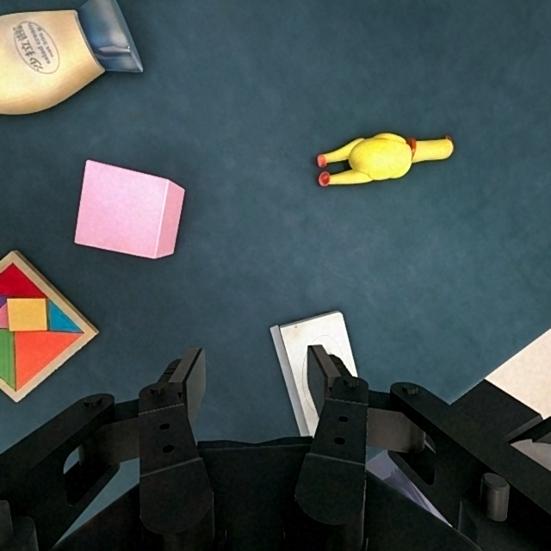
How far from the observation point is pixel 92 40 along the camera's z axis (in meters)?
0.280

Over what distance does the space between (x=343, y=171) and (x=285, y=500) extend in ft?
1.098

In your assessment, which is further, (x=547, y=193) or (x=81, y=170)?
(x=547, y=193)

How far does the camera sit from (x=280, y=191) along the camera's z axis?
1.137 ft

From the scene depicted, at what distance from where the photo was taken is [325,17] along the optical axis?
12.80 inches

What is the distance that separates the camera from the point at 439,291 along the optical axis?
377mm

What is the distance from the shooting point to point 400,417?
10.2 cm

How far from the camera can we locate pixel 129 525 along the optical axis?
0.194ft

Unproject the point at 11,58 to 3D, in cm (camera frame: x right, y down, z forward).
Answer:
(-22.9, -18.8, 27.3)

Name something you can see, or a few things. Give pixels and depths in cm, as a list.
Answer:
- yellow rubber chicken (393, 157): 31.5 cm

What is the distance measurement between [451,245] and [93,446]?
0.389 meters

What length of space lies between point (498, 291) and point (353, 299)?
0.179m

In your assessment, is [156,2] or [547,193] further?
[547,193]

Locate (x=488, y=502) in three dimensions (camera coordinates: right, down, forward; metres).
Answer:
(0.045, 0.048, 0.067)

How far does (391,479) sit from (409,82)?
0.631 meters

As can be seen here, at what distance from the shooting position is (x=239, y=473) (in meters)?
0.071

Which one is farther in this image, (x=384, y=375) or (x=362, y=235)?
(x=384, y=375)

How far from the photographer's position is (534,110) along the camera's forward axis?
1.163 ft
